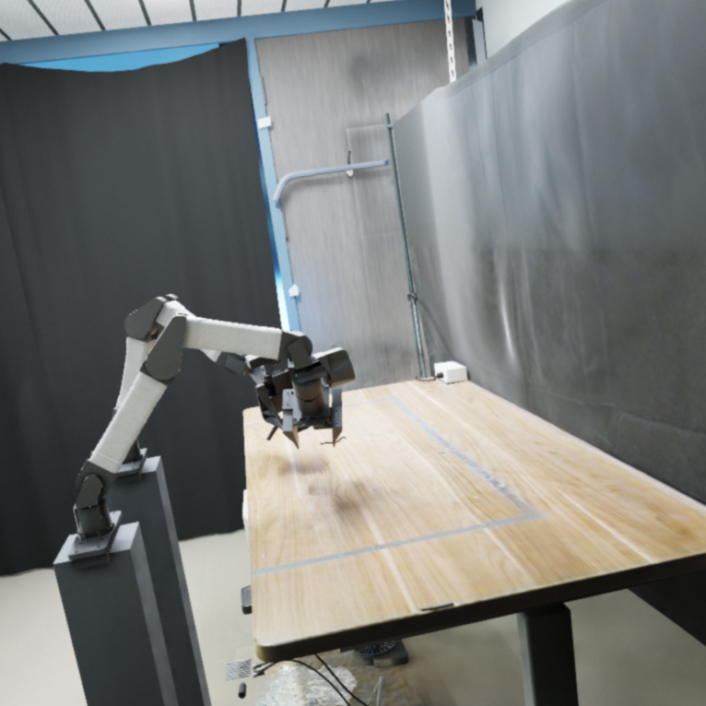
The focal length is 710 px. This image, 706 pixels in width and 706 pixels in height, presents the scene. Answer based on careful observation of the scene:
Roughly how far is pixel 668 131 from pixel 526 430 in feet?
2.45

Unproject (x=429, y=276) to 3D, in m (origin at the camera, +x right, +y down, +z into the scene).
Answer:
(0.260, -0.262, 2.460)

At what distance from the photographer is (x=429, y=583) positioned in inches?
39.85

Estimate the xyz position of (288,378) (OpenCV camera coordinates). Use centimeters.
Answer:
(-14.9, 5.9, 164.1)

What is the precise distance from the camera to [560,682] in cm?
100.0

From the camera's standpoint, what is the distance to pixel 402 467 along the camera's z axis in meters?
1.54

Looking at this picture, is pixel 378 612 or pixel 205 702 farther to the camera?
pixel 205 702

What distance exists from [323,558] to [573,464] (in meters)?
0.57

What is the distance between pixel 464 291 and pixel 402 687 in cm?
122.7

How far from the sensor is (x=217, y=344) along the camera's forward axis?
1.34 metres

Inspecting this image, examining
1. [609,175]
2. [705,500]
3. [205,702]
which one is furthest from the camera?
[205,702]

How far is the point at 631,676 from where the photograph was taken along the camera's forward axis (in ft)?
6.77

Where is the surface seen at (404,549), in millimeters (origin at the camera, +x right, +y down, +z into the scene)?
(82, 318, 1134)

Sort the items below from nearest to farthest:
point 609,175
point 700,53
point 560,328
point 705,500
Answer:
1. point 700,53
2. point 705,500
3. point 609,175
4. point 560,328

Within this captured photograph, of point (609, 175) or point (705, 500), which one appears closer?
point (705, 500)

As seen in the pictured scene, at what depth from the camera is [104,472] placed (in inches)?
51.65

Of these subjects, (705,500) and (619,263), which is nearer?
(705,500)

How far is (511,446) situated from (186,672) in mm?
1075

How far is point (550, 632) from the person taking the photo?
0.99 m

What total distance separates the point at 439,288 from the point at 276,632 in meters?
1.63

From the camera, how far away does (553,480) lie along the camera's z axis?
1342 mm

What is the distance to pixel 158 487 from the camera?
1793mm

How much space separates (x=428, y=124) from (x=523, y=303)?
0.78 meters
